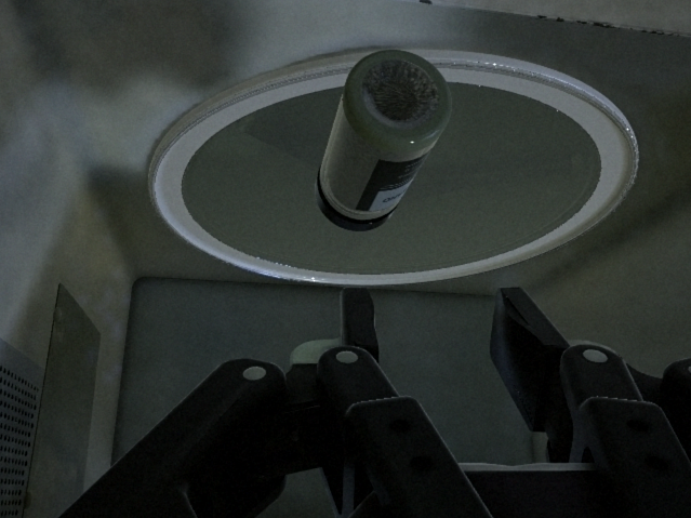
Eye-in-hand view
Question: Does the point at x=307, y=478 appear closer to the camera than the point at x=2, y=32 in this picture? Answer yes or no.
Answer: No

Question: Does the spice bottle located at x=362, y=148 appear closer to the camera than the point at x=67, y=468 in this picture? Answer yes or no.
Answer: Yes

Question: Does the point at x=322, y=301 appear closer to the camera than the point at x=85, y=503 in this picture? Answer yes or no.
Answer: No

